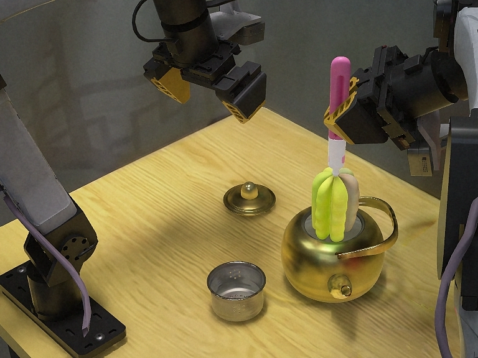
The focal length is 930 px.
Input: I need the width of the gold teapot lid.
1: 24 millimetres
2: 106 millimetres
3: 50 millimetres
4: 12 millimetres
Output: 3
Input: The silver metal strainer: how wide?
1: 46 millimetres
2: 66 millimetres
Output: 2
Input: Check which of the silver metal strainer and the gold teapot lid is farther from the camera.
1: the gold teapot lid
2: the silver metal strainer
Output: 1
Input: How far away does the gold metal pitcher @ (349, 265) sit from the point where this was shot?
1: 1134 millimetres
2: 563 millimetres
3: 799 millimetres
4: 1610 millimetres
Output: 1
